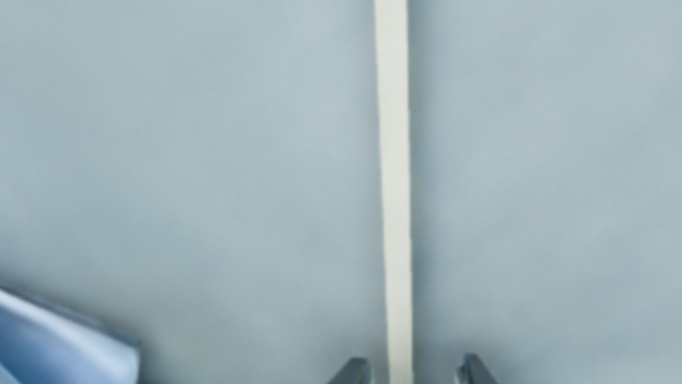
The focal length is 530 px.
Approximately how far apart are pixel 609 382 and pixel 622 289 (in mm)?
29

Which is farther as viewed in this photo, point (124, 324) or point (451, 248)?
point (124, 324)

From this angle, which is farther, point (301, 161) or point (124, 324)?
point (124, 324)

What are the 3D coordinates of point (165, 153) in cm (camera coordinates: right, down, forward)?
(-3.5, -0.8, 11.8)

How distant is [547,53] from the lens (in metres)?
0.098

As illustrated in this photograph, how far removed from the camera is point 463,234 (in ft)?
0.377

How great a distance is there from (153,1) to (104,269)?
6.2 centimetres

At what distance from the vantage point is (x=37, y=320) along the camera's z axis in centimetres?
13.6

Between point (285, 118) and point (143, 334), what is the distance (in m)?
0.067

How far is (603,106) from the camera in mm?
100

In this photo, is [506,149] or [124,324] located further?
[124,324]

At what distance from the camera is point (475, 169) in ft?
0.357

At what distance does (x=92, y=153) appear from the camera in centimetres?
12.1

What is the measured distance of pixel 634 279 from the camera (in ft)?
0.369

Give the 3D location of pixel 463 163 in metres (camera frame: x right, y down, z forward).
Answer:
(0.026, -0.006, 0.109)

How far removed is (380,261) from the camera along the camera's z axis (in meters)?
0.121

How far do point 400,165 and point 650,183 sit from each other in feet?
0.177

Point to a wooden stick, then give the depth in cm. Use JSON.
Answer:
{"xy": [390, 147], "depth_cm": 10.8}
